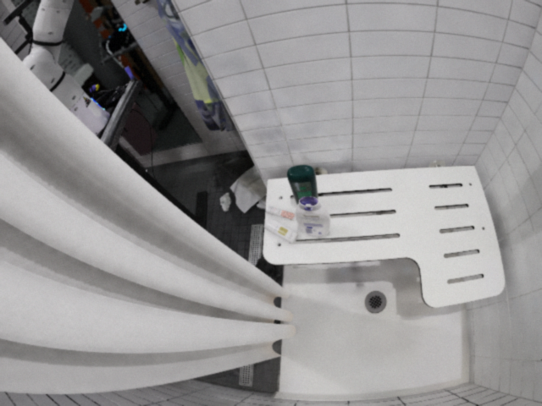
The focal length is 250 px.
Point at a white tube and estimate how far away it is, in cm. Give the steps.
Location: (281, 231)
Endpoints: (265, 222), (296, 239)
Size in the image = √((296 - 265)² + (239 - 222)²) = 35 px
Real size ≈ 12.4 cm
Depth = focal length · real size / size in the image = 250 · 12.4 / 35 = 88.6 cm
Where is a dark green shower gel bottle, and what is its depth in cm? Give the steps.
Location: (301, 179)
Endpoints: (290, 186), (316, 180)
Size in the image = √((316 - 290)² + (186 - 180)²) = 27 px
Real size ≈ 8.3 cm
Depth = focal length · real size / size in the image = 250 · 8.3 / 27 = 76.9 cm
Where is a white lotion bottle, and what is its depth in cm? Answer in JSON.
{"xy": [316, 219], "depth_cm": 74.2}
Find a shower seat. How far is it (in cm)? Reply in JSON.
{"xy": [422, 222], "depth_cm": 76.3}
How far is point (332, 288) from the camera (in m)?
1.20
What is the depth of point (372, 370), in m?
0.94
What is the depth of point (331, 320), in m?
1.12
